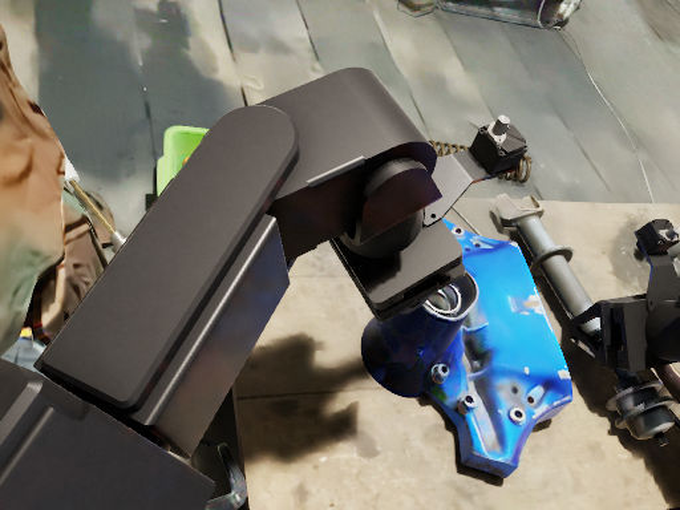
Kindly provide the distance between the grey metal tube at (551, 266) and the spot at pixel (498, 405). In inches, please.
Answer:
About 8.7 inches
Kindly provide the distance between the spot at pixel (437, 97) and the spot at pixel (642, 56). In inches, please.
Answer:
About 27.8 inches
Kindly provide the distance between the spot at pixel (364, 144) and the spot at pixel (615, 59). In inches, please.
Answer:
About 60.8 inches
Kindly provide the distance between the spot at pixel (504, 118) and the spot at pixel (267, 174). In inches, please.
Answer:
About 7.3 inches
